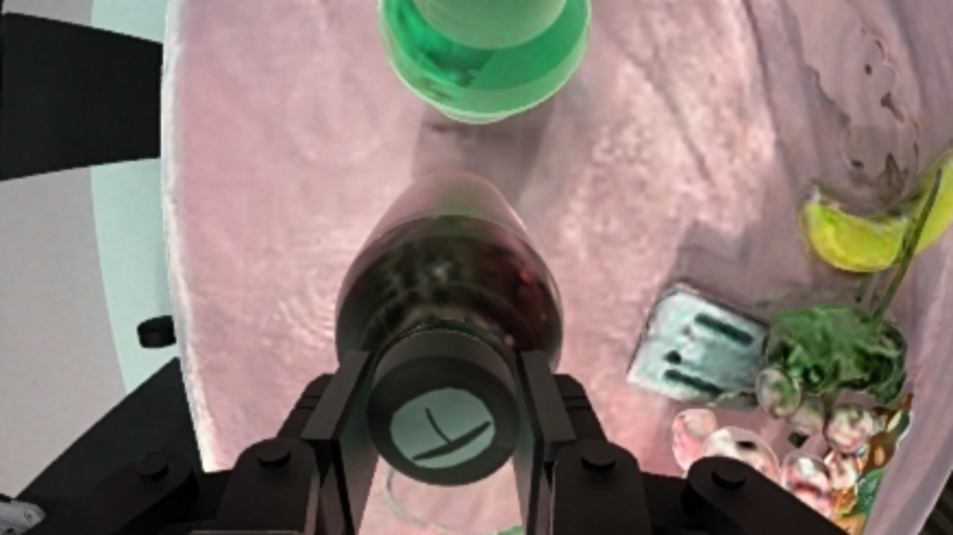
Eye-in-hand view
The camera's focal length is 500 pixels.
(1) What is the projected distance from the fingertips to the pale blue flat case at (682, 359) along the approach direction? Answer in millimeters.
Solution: ~165 millimeters
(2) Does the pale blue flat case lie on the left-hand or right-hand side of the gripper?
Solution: right
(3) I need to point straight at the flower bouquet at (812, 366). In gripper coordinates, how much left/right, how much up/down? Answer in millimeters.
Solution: 215 millimeters right and 59 millimeters down
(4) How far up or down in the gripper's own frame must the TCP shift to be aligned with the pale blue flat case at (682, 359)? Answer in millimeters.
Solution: 67 millimeters down
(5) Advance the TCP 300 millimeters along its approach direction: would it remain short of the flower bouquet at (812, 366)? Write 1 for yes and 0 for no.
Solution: 0
